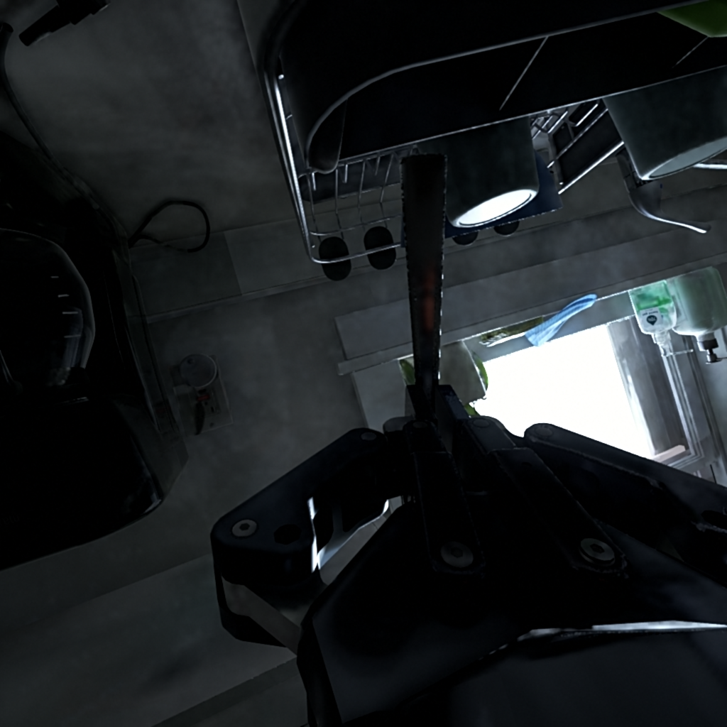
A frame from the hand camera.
lens-to-blue towel at (539, 336) distance - 75.4 centimetres
estimated depth of pixel (179, 342) - 59.3 centimetres
depth reading for pixel (448, 33) - 13.5 centimetres
